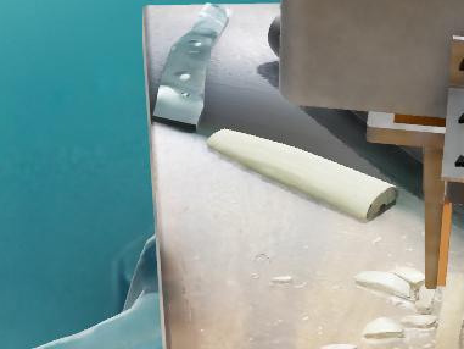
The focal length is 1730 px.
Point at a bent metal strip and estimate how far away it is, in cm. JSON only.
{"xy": [189, 93], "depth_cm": 83.3}
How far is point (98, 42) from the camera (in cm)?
147.2
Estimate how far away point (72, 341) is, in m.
1.460
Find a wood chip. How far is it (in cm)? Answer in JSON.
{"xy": [372, 277], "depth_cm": 69.3}
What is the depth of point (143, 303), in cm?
142.5
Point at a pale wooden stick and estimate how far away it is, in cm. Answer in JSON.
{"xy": [362, 200], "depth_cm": 73.8}
